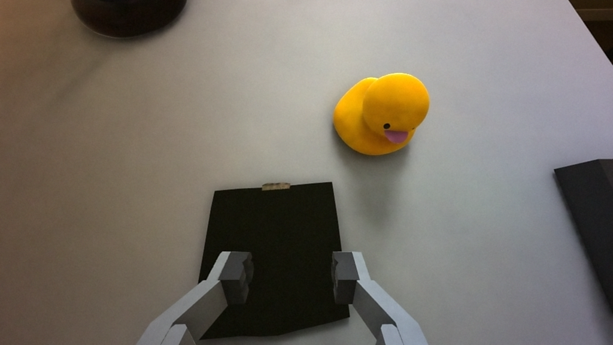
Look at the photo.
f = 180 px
the yellow rubber duck at (369, 111) depth estimate - 12.2 centimeters
deeper object, the point at (501, 287) vs the point at (579, 151) - The point at (579, 151)
lens-to-point at (446, 117) distance - 17.7 centimeters
depth to the point at (100, 336) - 12.2 centimeters
the point at (350, 23) camera depth - 20.9 centimeters
estimated depth of the point at (171, 103) - 17.4 centimeters
